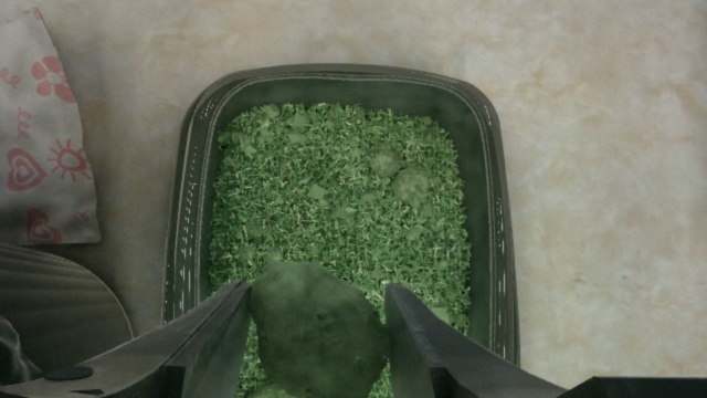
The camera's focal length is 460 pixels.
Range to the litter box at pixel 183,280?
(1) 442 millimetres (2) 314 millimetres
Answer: 2
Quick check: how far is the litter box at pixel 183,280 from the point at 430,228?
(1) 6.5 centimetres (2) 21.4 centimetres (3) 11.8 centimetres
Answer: 2
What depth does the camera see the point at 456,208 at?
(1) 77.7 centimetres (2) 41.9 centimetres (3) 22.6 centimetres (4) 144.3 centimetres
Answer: 2
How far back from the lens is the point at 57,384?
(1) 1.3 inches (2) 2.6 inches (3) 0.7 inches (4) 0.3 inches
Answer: 2
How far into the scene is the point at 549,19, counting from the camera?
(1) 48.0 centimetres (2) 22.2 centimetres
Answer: 1
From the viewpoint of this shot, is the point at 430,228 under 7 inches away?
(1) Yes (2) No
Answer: 2
